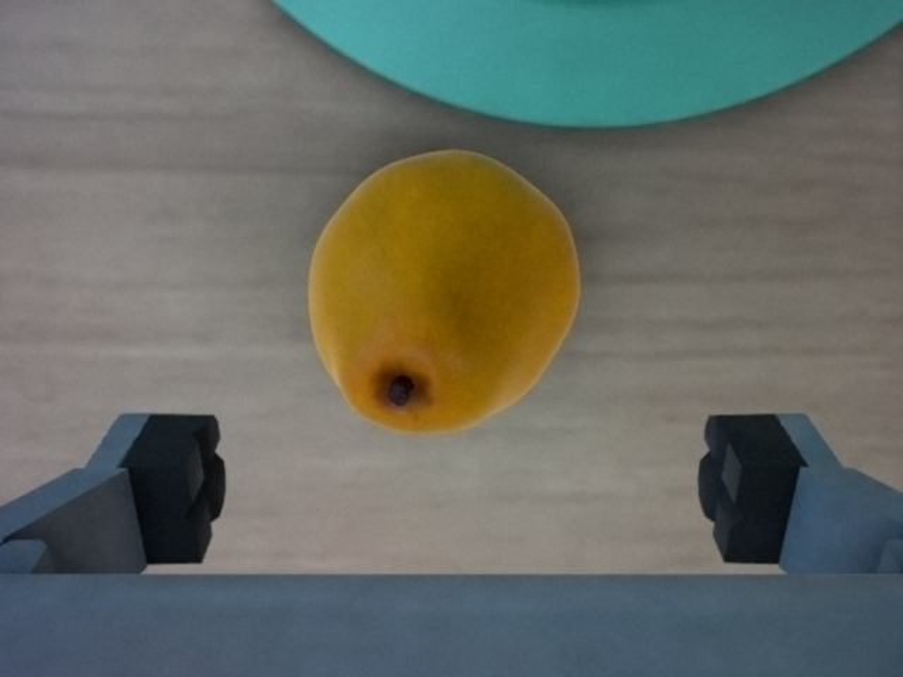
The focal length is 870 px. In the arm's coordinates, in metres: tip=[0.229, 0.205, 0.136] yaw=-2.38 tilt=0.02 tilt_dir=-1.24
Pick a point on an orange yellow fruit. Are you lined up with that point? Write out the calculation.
Orange yellow fruit: pixel (490, 282)
Where the gripper would land: (457, 321)
Error right in the picture ≈ 0.008 m
Error up in the picture ≈ 0.004 m
Picture right, in the arm's axes = (cos(yaw), sin(yaw)) = (cos(-2.38), sin(-2.38)) = (-0.724, -0.690)
Picture up, in the arm's axes = (-sin(yaw), cos(yaw)) = (0.690, -0.724)
Move = error right × picture right + error up × picture up = 0.008 × (-0.724, -0.690) + 0.004 × (0.690, -0.724) = (-0.003, -0.008) m
Target = tip + move = (0.229, 0.205) + (-0.003, -0.008) = (0.226, 0.197) m
Distance to move = √((-0.003)² + (-0.008)²) = 0.009 m
Lined up (within 0.02 m)? 0.009 < 0.02, so yes
